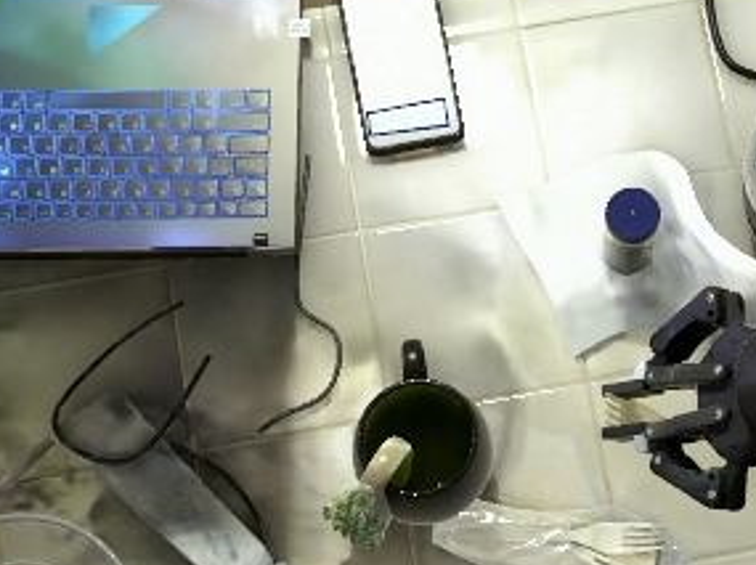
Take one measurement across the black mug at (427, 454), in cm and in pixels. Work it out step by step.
Real size ~ 10.7 cm
Opposite edges: (376, 396), (472, 505)
Apparent size = sqrt((472 - 376)**2 + (505 - 396)**2) = 145 px
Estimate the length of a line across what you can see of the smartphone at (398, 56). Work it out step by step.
Real size ~ 8.0 cm
Opposite edges: (350, 66), (447, 47)
Apparent size = sqrt((447 - 350)**2 + (66 - 47)**2) = 99 px
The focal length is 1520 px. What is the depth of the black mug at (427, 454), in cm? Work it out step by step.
Distance = focal length * real size / apparent size = 1520 * 10.7 / 145 = 112.2 cm
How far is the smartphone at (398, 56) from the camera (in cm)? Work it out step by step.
Distance = focal length * real size / apparent size = 1520 * 8.0 / 99 = 122.8 cm
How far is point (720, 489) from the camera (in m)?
0.873
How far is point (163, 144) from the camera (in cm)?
119.9
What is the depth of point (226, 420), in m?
1.172
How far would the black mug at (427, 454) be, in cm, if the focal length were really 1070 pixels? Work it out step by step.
Distance = focal length * real size / apparent size = 1070 * 10.7 / 145 = 79.0 cm
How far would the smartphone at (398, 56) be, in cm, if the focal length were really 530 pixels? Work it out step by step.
Distance = focal length * real size / apparent size = 530 * 8.0 / 99 = 42.8 cm
